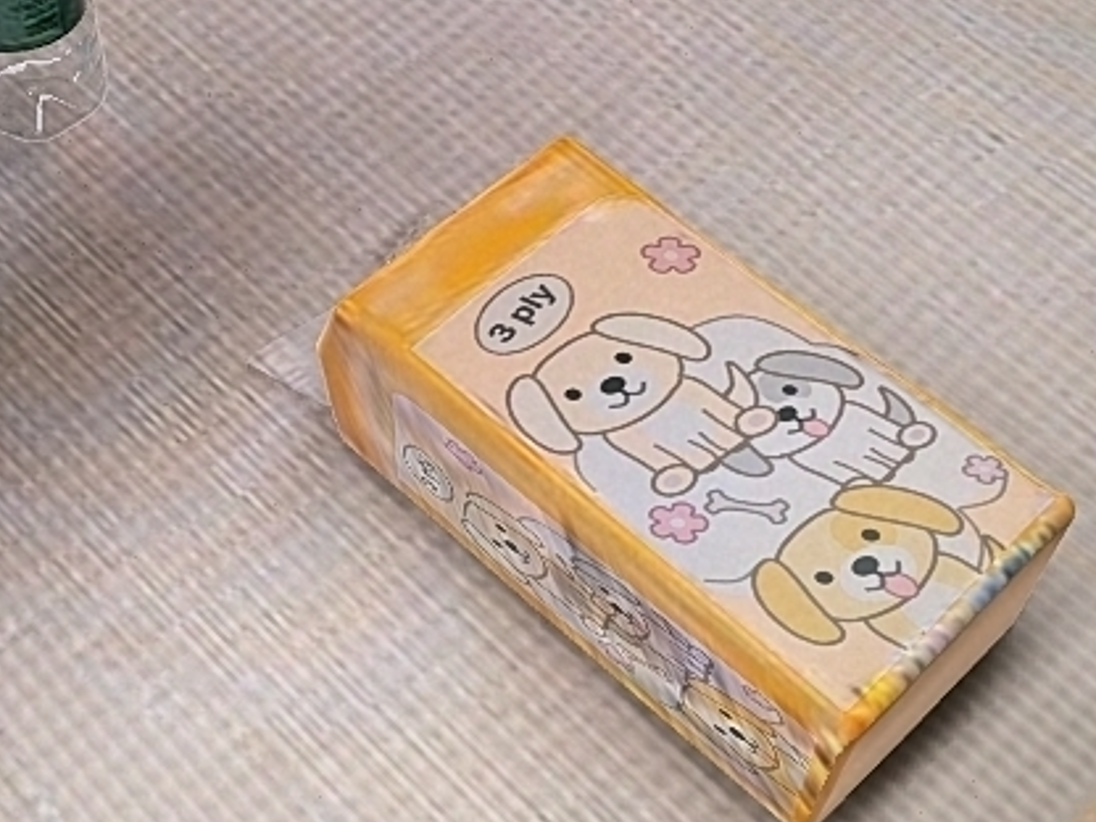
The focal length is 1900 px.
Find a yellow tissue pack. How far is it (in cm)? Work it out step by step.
Location: (839, 499)
Edge pixels: (419, 223), (955, 684)
Span in pixels = sqrt((955 - 419)^2 + (684 - 223)^2) = 707 px
True span: about 25.6 cm
Depth = focal length * true span / span in pixels = 1900 * 25.6 / 707 = 68.8 cm
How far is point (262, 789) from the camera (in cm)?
69.4
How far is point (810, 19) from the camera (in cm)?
89.8
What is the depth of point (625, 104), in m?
0.869
